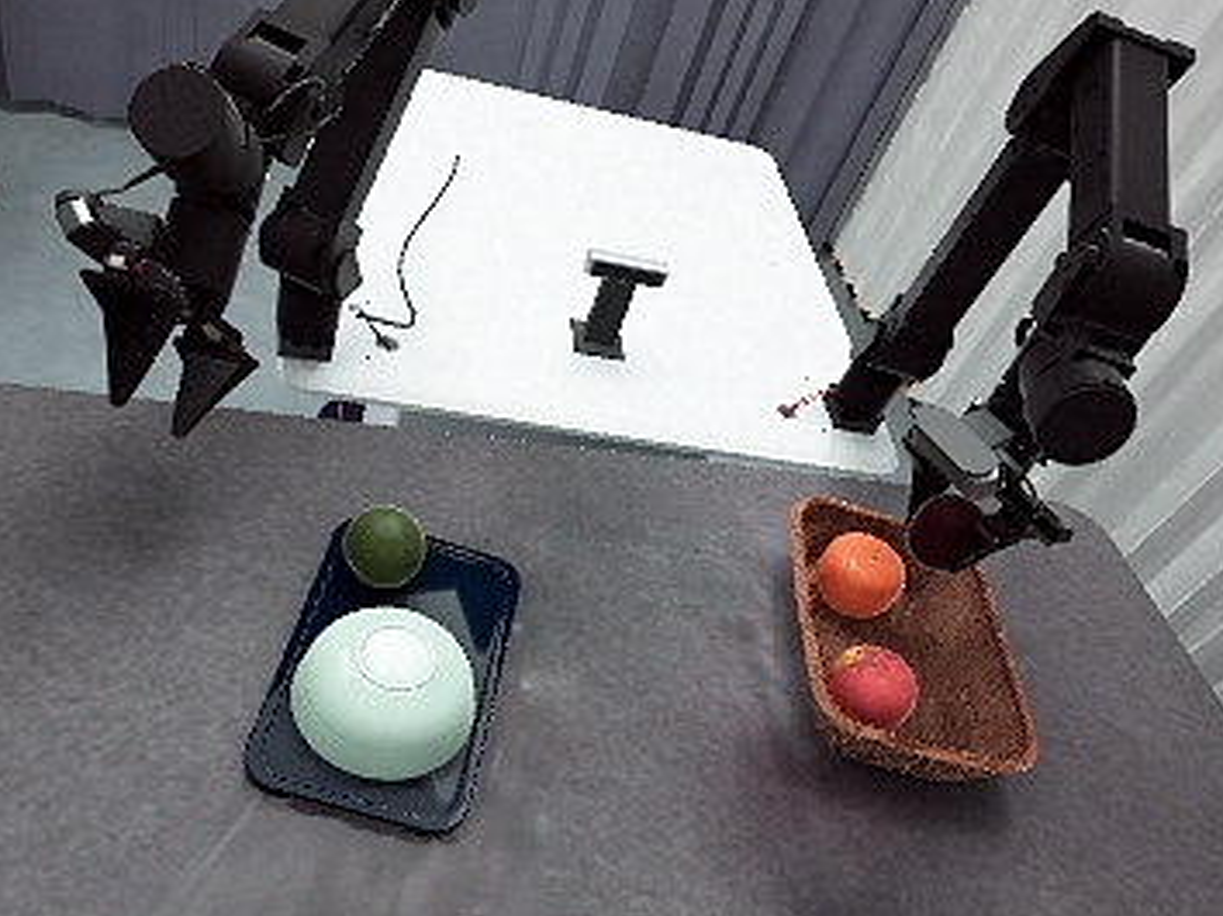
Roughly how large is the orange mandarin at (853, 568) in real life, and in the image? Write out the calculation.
Physical size ~ 7.5 cm
Edges: (829, 544), (889, 604)
Size in the image = sqrt((889 - 829)**2 + (604 - 544)**2) = 85 px
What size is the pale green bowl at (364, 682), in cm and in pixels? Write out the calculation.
Physical size ~ 13.0 cm
Edges: (290, 694), (473, 694)
Size in the image = 473 - 290 = 183 px
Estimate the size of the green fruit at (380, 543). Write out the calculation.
Physical size ~ 6.5 cm
Edges: (355, 518), (414, 577)
Size in the image = sqrt((414 - 355)**2 + (577 - 518)**2) = 83 px
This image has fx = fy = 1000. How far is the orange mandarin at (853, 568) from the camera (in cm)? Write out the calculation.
Distance = focal length * physical size / size in the image = 1000 * 7.5 / 85 = 88.2 cm
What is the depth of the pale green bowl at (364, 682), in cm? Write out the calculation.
Distance = focal length * physical size / size in the image = 1000 * 13.0 / 183 = 71.0 cm
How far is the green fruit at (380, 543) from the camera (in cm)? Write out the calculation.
Distance = focal length * physical size / size in the image = 1000 * 6.5 / 83 = 78.3 cm
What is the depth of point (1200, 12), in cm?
193.6
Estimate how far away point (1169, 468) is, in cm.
196.6
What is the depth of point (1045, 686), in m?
0.973
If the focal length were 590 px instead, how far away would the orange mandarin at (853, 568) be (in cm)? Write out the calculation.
Distance = focal length * physical size / size in the image = 590 * 7.5 / 85 = 52.1 cm
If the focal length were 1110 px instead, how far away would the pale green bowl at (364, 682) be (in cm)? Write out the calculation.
Distance = focal length * physical size / size in the image = 1110 * 13.0 / 183 = 78.9 cm
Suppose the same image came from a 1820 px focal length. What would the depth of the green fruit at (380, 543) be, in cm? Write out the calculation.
Distance = focal length * physical size / size in the image = 1820 * 6.5 / 83 = 142.5 cm
